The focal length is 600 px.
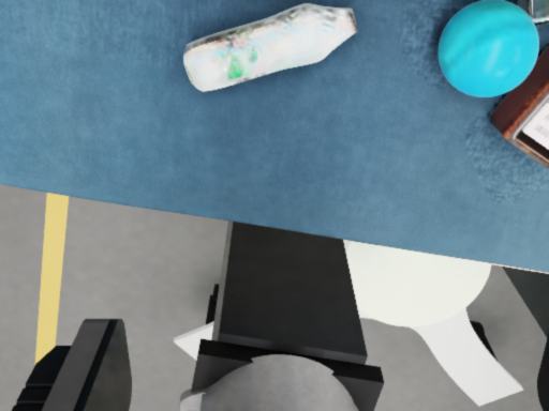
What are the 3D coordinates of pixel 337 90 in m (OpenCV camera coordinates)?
(0.046, -0.085, 0.446)

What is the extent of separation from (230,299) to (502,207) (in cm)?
26.9

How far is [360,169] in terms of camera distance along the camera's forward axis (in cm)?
47.5

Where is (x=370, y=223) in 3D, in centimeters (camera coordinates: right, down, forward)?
(7.9, 1.5, 49.6)

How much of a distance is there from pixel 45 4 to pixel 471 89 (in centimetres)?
29.6

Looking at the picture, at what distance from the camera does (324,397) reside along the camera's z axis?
520 mm

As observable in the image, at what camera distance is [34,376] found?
107mm

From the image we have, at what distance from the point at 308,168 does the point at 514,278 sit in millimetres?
701

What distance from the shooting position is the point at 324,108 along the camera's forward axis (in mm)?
452

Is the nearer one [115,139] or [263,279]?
[115,139]

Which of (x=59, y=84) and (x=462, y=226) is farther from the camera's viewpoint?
(x=462, y=226)

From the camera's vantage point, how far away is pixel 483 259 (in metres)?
0.512

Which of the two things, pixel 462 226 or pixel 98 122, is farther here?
pixel 462 226

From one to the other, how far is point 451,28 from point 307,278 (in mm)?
342

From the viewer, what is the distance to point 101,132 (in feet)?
1.511

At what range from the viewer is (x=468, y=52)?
378mm

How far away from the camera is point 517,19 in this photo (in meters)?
0.373
